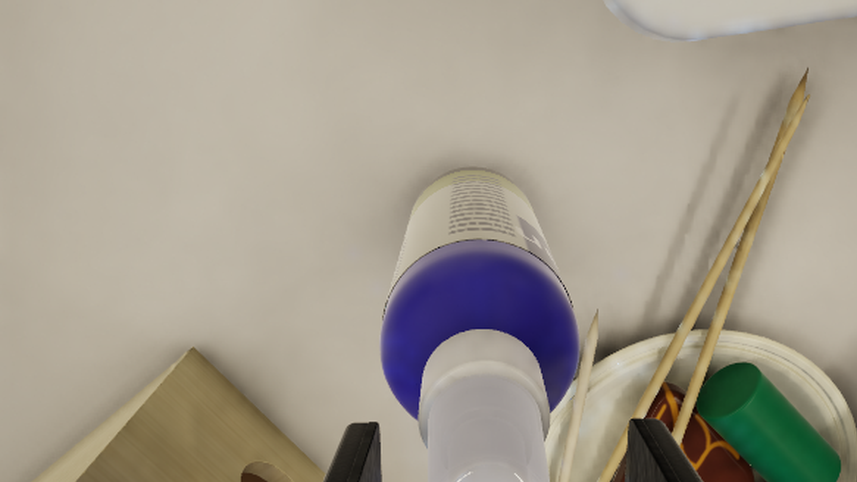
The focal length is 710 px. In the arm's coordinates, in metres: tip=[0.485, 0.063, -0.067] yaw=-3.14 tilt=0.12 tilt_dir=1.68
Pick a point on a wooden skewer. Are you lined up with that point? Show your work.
Wooden skewer: pixel (694, 391)
Where the gripper would land: (499, 429)
Gap right in the picture ~ 0.084 m
Gap up in the picture ~ -0.050 m, ignoring height (the point only appears above the landing spot because of the viewpoint)
Picture right, in the arm's axes = (cos(yaw), sin(yaw)) = (cos(-3.14), sin(-3.14)) = (-1.000, -0.002)
Picture up, in the arm's axes = (-sin(yaw), cos(yaw)) = (0.002, -1.000)
Move = gap right * picture right + gap up * picture up = 0.084 * (-1.000, -0.002) + (-0.050) * (0.002, -1.000) = (-0.084, 0.050) m
Goal = tip + move = (0.485, 0.063) + (-0.084, 0.050) = (0.401, 0.113) m
Distance to move = sqrt((-0.084)**2 + 0.050**2) = 0.098 m
Lined up (within 0.02 m)? 0.098 >= 0.02, so no
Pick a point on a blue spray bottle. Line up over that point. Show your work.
Blue spray bottle: pixel (497, 315)
Where the gripper would land: (499, 429)
Gap right in the picture ~ -0.001 m
Gap up in the picture ~ 0.026 m
Picture right, in the arm's axes = (cos(yaw), sin(yaw)) = (cos(-3.14), sin(-3.14)) = (-1.000, -0.002)
Picture up, in the arm's axes = (-sin(yaw), cos(yaw)) = (0.002, -1.000)
Move = gap right * picture right + gap up * picture up = -0.001 * (-1.000, -0.002) + 0.026 * (0.002, -1.000) = (0.001, -0.026) m
Goal = tip + move = (0.485, 0.063) + (0.001, -0.026) = (0.486, 0.037) m
Distance to move = sqrt(0.001**2 + (-0.026)**2) = 0.026 m
Already lined up (within 0.02 m)? 0.026 >= 0.02, so no
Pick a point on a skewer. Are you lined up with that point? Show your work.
Skewer: pixel (740, 222)
Where the gripper would land: (499, 429)
Gap right in the picture ~ 0.092 m
Gap up in the picture ~ 0.019 m
Picture right, in the arm's axes = (cos(yaw), sin(yaw)) = (cos(-3.14), sin(-3.14)) = (-1.000, -0.002)
Picture up, in the arm's axes = (-sin(yaw), cos(yaw)) = (0.002, -1.000)
Move = gap right * picture right + gap up * picture up = 0.092 * (-1.000, -0.002) + 0.019 * (0.002, -1.000) = (-0.092, -0.019) m
Goal = tip + move = (0.485, 0.063) + (-0.092, -0.019) = (0.393, 0.044) m
Distance to move = sqrt((-0.092)**2 + (-0.019)**2) = 0.094 m
Lined up (within 0.02 m)? 0.094 >= 0.02, so no
